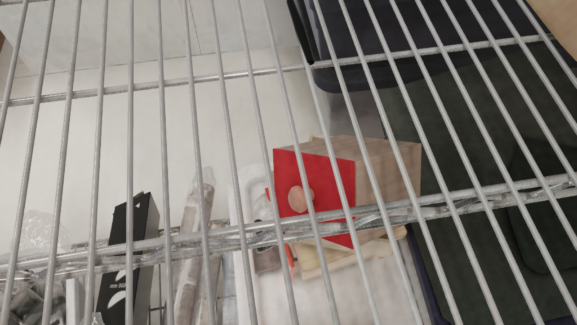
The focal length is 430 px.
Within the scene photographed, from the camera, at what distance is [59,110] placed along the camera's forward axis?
117.3 centimetres

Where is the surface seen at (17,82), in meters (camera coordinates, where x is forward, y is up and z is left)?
(1.222, 0.228, 0.775)

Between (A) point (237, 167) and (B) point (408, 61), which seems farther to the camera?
(A) point (237, 167)

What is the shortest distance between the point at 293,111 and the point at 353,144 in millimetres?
713

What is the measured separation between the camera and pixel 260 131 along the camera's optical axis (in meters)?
0.27

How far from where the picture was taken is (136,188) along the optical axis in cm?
105.6

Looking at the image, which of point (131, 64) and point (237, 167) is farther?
point (237, 167)

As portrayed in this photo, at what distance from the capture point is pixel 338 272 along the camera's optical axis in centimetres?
65.0

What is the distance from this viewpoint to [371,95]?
0.86m

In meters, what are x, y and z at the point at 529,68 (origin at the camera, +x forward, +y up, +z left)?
(0.751, 0.165, -0.425)

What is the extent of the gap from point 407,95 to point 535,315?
147 mm

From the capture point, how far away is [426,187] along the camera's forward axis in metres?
0.62

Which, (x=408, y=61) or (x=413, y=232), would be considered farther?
(x=408, y=61)

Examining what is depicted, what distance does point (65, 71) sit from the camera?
4.076 ft

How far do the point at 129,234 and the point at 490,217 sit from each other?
0.20 metres

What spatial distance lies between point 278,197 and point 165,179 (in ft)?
0.81

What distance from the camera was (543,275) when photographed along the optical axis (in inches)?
22.57
